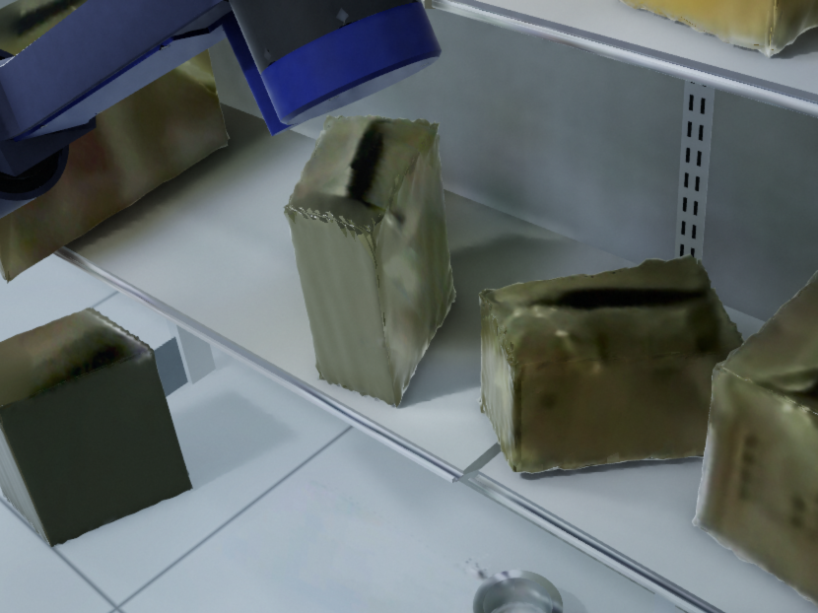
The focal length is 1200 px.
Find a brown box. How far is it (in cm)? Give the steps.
Pixel: (101, 442)
Edges: (37, 327), (118, 519)
Span in pixels = √((118 − 37)² + (519 − 327)²) = 208 px
Physical span ≈ 31.0 cm
Depth = focal length × physical span ÷ span in pixels = 1200 × 31.0 ÷ 208 = 178.8 cm
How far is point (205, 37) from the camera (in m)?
0.40
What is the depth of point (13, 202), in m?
0.47
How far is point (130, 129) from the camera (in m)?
1.30
